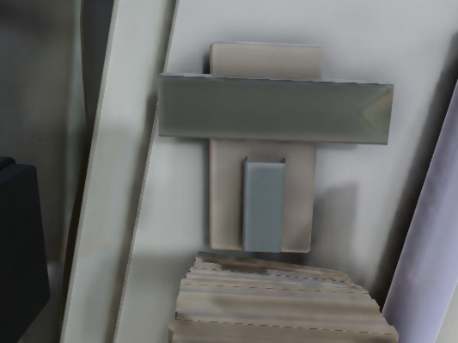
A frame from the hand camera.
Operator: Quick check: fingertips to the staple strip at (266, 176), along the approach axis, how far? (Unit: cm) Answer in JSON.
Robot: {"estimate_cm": 3.7}
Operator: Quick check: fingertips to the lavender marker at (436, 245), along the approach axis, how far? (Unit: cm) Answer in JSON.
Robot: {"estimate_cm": 3.6}
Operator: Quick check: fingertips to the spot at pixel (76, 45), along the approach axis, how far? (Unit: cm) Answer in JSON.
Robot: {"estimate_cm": 7.7}
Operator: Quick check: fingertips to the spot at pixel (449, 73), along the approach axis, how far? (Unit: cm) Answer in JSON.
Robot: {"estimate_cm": 5.1}
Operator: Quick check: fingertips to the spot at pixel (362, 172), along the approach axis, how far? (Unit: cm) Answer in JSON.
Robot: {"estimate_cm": 5.1}
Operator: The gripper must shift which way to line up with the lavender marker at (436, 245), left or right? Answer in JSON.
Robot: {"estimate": "right"}
